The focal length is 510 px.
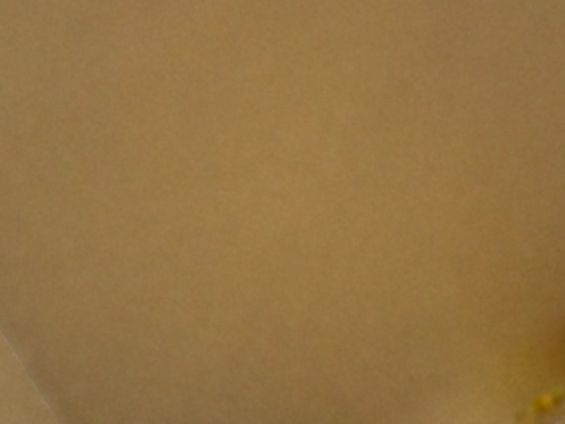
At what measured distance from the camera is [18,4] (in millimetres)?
115

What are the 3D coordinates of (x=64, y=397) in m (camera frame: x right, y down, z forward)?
(-0.042, 0.036, 0.097)

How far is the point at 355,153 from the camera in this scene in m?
0.105

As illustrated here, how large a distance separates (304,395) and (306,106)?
2.25 inches

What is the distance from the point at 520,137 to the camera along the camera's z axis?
10.4 centimetres

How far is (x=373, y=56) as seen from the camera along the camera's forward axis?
0.109m

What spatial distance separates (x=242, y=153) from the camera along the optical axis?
0.347 feet

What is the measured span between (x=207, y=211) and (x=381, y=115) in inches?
1.55

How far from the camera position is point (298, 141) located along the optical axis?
106mm

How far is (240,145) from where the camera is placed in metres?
0.106

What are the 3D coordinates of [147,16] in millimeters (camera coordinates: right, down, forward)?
(-27, -38, 113)

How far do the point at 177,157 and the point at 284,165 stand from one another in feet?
0.070

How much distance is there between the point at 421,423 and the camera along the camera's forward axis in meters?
0.092

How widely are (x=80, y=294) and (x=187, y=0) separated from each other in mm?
63

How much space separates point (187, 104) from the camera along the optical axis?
0.109 meters

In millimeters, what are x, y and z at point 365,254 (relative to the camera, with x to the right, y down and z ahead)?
(16, 9, 100)
